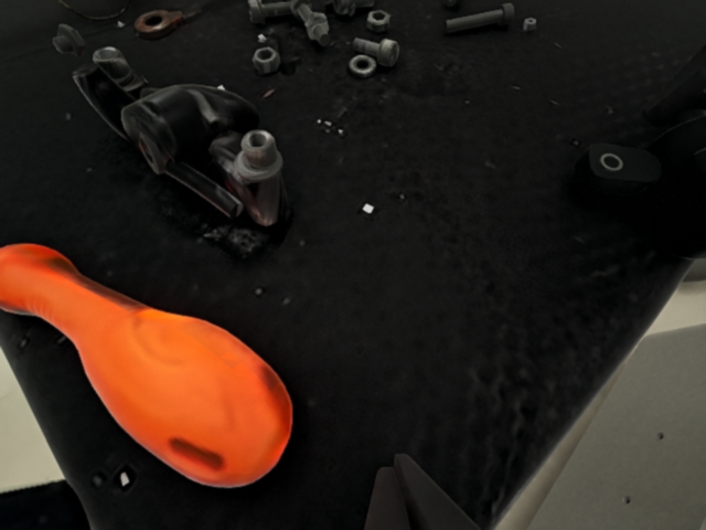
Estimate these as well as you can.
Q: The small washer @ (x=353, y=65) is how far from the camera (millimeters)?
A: 144
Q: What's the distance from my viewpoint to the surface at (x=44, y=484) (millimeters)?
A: 87
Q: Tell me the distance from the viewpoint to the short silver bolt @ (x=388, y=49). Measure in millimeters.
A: 138
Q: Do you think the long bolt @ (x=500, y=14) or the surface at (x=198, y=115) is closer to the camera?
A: surface at (x=198, y=115)
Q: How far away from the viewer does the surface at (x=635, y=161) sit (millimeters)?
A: 108
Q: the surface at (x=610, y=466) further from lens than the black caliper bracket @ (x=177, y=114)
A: yes
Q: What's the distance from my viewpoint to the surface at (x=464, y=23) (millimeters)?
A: 151
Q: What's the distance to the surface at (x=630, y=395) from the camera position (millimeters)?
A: 423
